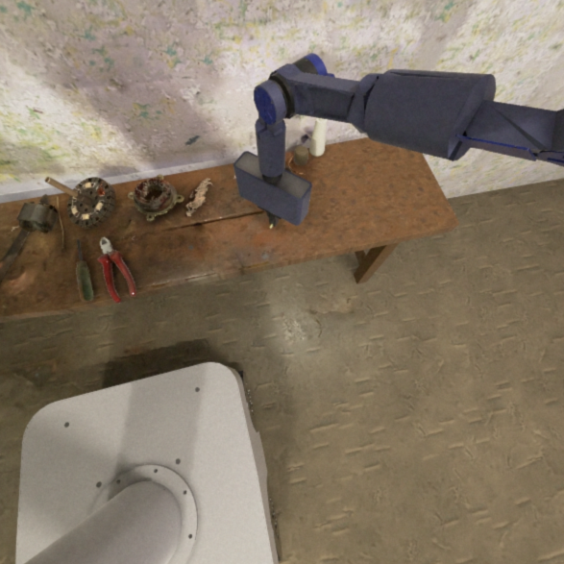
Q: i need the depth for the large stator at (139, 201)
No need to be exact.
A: 69 centimeters.
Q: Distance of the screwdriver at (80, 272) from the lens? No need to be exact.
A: 65 centimeters.
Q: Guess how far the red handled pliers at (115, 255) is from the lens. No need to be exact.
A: 66 centimeters.
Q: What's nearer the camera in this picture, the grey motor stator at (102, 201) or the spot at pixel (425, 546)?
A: The grey motor stator at (102, 201).
